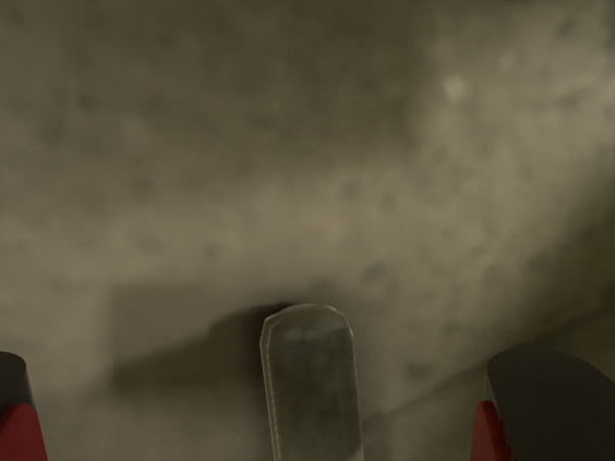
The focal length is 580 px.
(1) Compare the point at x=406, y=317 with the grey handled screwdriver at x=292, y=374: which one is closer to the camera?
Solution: the grey handled screwdriver at x=292, y=374
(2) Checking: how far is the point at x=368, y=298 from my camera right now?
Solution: 7.8 inches
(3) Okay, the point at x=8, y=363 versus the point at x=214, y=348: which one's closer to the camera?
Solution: the point at x=8, y=363
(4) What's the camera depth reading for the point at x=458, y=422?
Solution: 8.3 inches
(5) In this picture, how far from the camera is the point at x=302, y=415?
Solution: 6.8 inches
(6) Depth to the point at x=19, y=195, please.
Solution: 6.9 inches
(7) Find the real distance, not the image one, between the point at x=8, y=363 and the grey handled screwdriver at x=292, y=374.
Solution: 2.9 inches
